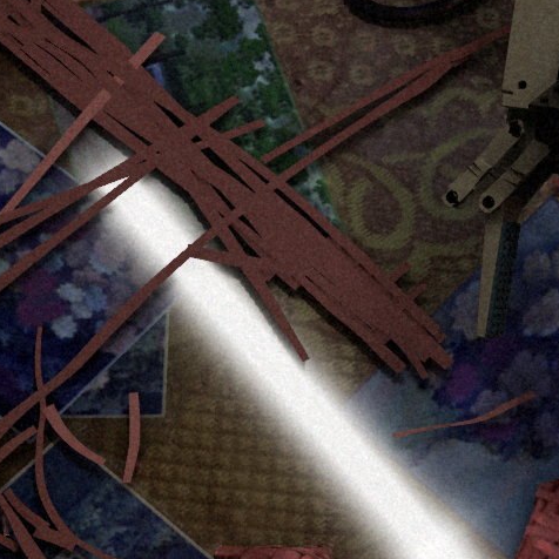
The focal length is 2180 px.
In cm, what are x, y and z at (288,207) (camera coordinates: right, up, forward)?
(0.5, 3.9, 116.9)

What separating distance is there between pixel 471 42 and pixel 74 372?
29.9cm

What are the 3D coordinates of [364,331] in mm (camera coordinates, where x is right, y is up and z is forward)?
(44, -27, 1133)

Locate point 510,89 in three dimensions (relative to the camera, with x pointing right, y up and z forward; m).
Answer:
(0.107, 0.088, 1.004)

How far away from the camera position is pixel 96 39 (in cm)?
122.1

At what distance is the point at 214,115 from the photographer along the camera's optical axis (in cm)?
119.7

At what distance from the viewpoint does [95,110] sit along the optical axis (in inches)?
47.15

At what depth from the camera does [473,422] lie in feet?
3.637

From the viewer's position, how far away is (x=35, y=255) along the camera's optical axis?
3.781 ft

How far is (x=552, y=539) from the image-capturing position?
1.068 m

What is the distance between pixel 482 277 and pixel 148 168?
23.9 cm

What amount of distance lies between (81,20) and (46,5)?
0.023 metres

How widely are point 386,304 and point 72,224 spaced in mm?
174

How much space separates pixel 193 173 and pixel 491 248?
224 mm

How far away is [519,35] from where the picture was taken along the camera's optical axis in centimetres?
100.3

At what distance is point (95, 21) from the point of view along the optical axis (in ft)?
4.027

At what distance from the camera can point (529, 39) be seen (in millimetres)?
1001
